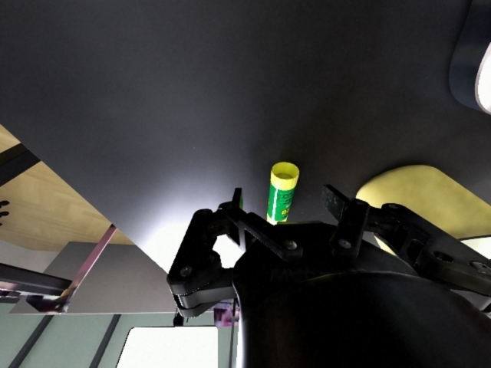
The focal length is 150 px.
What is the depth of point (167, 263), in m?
0.510
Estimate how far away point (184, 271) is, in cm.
6.6
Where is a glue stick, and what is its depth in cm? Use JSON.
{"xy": [278, 207], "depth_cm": 18.4}
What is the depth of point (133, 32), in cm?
9.4
